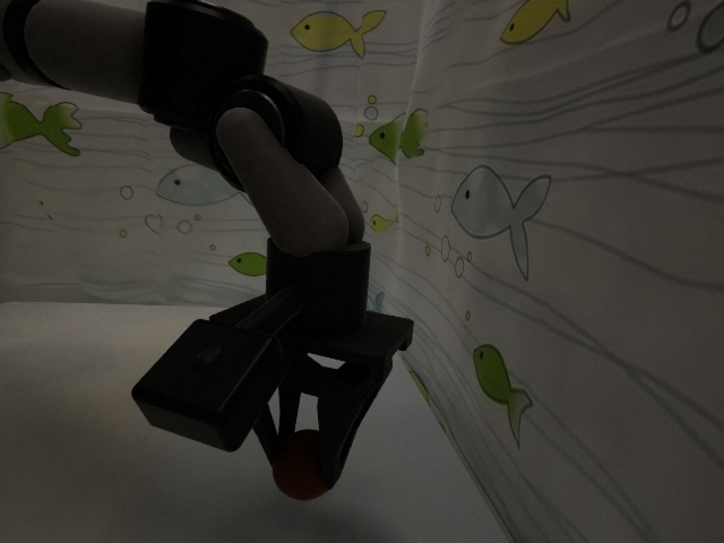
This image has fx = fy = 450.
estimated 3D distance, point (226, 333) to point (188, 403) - 0.03 m.
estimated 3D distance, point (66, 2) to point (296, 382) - 0.28 m.
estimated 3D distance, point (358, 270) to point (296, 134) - 0.07 m.
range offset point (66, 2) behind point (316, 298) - 0.06 m.
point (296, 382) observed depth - 0.23 m.
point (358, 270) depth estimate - 0.23 m.
